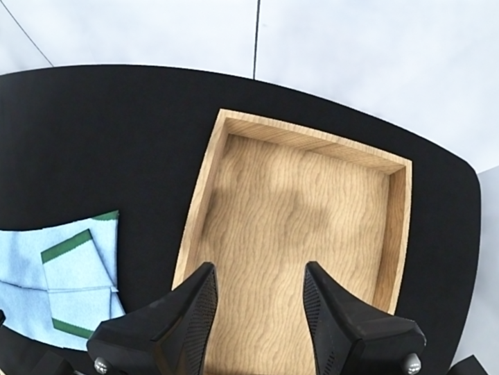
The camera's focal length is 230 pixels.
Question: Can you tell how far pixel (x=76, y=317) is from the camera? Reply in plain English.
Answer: That's 18.2 cm.

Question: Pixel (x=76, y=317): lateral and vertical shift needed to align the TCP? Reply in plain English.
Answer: That's 21.5 cm left and 11.1 cm down.

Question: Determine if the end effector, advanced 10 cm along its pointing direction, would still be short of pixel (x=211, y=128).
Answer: yes

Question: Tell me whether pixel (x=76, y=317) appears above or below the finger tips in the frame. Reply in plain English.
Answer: Pixel (x=76, y=317) appears below the finger tips in the frame.

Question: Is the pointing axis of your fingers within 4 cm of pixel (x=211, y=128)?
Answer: no

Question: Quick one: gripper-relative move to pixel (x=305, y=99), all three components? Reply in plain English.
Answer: Shift 5.3 cm right, 11.4 cm up and 19.1 cm forward.

